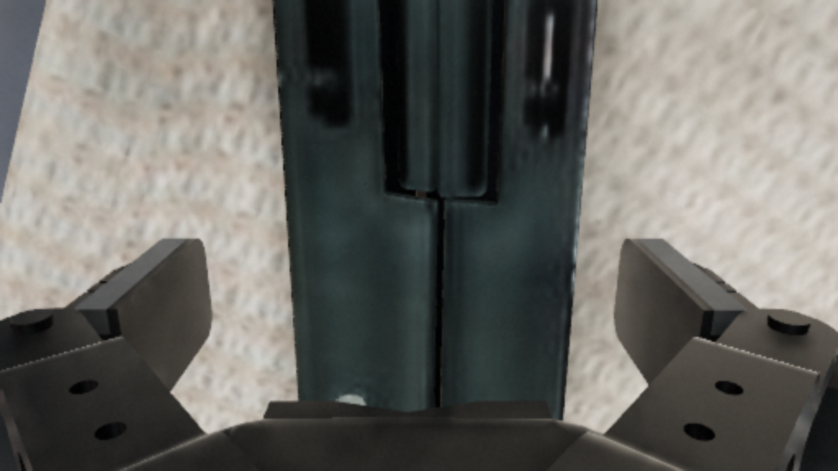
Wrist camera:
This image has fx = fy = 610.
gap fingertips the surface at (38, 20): 265 millimeters
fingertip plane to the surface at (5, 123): 183 millimeters
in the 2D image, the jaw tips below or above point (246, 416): Above
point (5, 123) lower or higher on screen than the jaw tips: Higher
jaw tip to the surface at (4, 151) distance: 279 millimeters
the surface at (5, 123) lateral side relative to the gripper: Left
